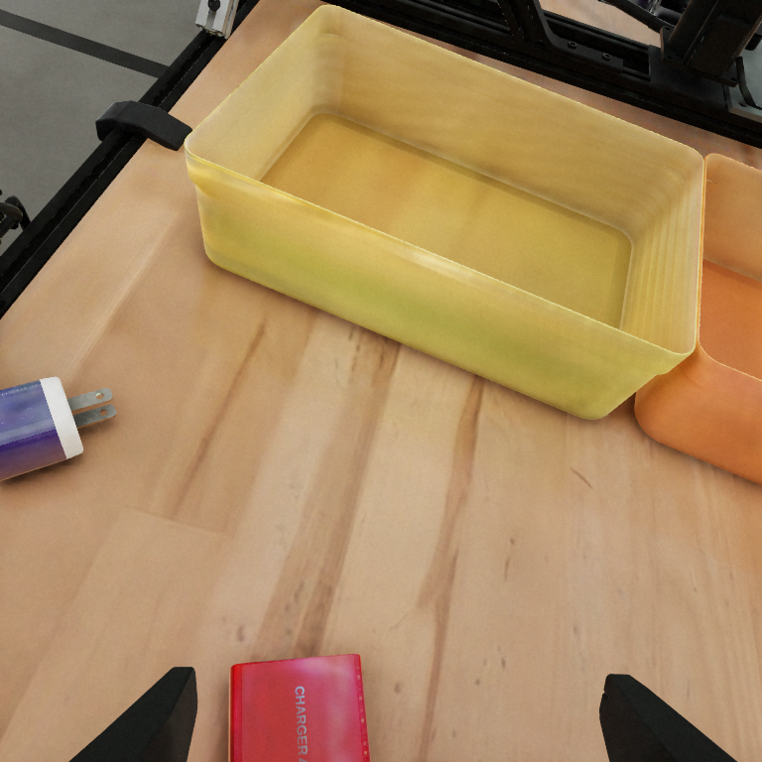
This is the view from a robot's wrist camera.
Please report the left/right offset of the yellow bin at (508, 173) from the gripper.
That's 8.2 centimetres to the right.
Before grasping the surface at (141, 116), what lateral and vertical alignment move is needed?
14.8 centimetres to the left and 13.9 centimetres up, then it's aligned.
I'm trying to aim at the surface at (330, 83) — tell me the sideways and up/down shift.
Roughly 3.8 centimetres to the left and 16.5 centimetres up.
